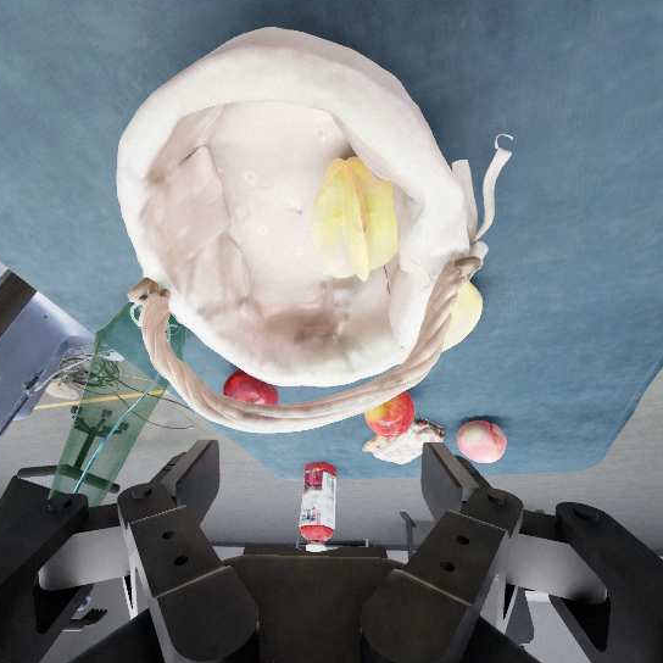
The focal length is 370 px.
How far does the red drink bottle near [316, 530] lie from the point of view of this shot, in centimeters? about 73.9cm
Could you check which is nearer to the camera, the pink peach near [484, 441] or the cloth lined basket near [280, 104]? the cloth lined basket
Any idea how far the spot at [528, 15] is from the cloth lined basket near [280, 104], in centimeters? about 15.3cm
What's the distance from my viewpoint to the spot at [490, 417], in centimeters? about 61.9cm
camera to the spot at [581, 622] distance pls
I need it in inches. about 3.3in
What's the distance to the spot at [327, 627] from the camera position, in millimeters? about 59mm
